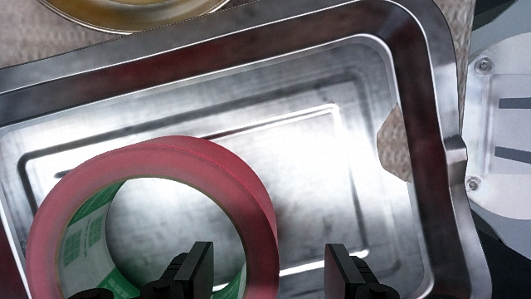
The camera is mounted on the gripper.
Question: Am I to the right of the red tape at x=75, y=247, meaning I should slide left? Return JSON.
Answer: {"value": true}

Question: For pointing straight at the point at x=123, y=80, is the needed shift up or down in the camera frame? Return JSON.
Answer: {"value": "up"}

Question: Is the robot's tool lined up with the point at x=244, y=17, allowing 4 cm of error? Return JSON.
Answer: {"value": false}

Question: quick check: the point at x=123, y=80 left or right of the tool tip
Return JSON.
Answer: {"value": "left"}

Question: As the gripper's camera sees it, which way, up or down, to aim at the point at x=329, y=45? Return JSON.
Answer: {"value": "up"}

